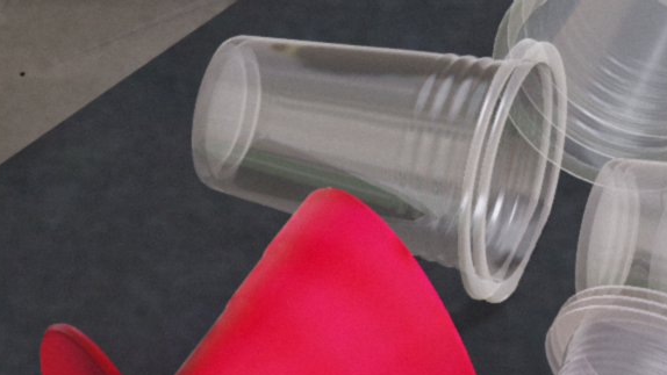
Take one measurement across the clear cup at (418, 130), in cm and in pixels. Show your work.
Physical span ≈ 9.6 cm
Opposite edges: (218, 47), (555, 188)
Span in the image = √((555 − 218)² + (188 − 47)²) = 365 px
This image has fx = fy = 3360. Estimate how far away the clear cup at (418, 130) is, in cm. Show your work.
Distance = focal length × physical span ÷ span in the image = 3360 × 9.6 ÷ 365 = 88.4 cm
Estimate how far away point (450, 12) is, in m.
0.929
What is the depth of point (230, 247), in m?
0.878
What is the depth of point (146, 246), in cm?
87.7
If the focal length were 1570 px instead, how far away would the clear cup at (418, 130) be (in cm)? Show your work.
Distance = focal length × physical span ÷ span in the image = 1570 × 9.6 ÷ 365 = 41.3 cm
